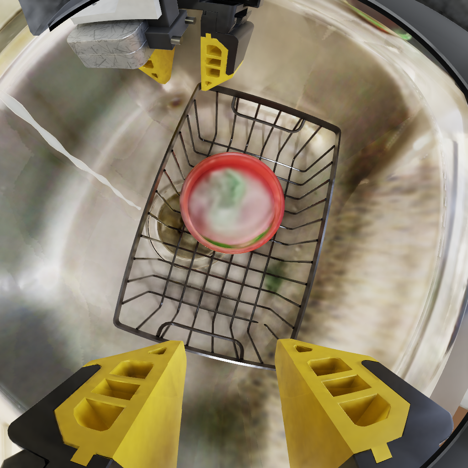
<question>How much space is there between your fingertips and the black wire basket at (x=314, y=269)?</question>
<answer>146 mm</answer>
<question>how far till the fingertips are even with the surface at (x=206, y=13)</question>
<answer>74 mm</answer>
<question>how far forward must the claw go to be level with the surface at (x=152, y=73)</question>
<answer>139 mm</answer>
